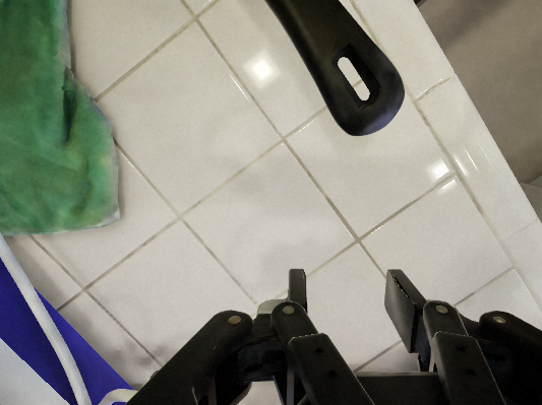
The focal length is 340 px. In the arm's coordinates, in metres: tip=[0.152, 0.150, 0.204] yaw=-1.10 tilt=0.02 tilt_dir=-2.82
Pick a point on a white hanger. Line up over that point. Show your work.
White hanger: at (61, 345)
Going straight down, the gripper lands at: (319, 214)
Offset right in the picture ~ -0.182 m
Offset up in the picture ~ -0.077 m
Picture right, in the arm's axes = (cos(yaw), sin(yaw)) = (cos(-1.10), sin(-1.10)) = (0.454, -0.891)
Picture up, in the arm's axes = (-sin(yaw), cos(yaw)) = (0.891, 0.454)
Move = offset right * picture right + offset up * picture up = -0.182 * (0.454, -0.891) + (-0.077) * (0.891, 0.454) = (-0.151, 0.127) m
Goal = tip + move = (0.152, 0.150) + (-0.151, 0.127) = (0.001, 0.277) m
Distance to move = sqrt((-0.151)**2 + 0.127**2) = 0.197 m
Lined up to begin with (within 0.02 m)? 0.197 >= 0.02, so no
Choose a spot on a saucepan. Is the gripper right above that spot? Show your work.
Saucepan: at (333, 40)
Going straight down, the gripper lands at: (319, 214)
Offset right in the picture ~ -0.009 m, after correcting for the viewing angle (in raw pixels, the point is right of the landing spot)
Offset up in the picture ~ 0.116 m
Picture right, in the arm's axes = (cos(yaw), sin(yaw)) = (cos(-1.10), sin(-1.10)) = (0.454, -0.891)
Picture up, in the arm's axes = (-sin(yaw), cos(yaw)) = (0.891, 0.454)
Move = offset right * picture right + offset up * picture up = -0.009 * (0.454, -0.891) + 0.116 * (0.891, 0.454) = (0.099, 0.061) m
Goal = tip + move = (0.152, 0.150) + (0.099, 0.061) = (0.251, 0.211) m
Distance to move = sqrt(0.099**2 + 0.061**2) = 0.116 m
Lined up (within 0.02 m)? 0.116 >= 0.02, so no
